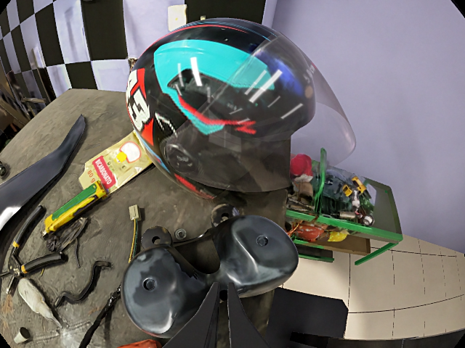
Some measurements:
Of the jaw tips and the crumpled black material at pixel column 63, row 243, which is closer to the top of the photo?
the crumpled black material at pixel column 63, row 243

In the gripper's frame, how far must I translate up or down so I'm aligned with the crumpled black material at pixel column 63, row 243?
down by 59 mm

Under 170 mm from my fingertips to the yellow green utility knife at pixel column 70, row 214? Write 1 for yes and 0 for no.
0

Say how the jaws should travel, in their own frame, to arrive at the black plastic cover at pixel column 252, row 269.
right by 23 mm / down by 29 mm / forward by 43 mm

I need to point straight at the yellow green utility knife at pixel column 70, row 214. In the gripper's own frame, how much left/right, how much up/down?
left by 246 mm / down by 28 mm

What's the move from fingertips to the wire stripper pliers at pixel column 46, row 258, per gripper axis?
left by 267 mm / down by 70 mm / forward by 43 mm

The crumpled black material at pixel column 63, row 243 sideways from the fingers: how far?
left by 246 mm

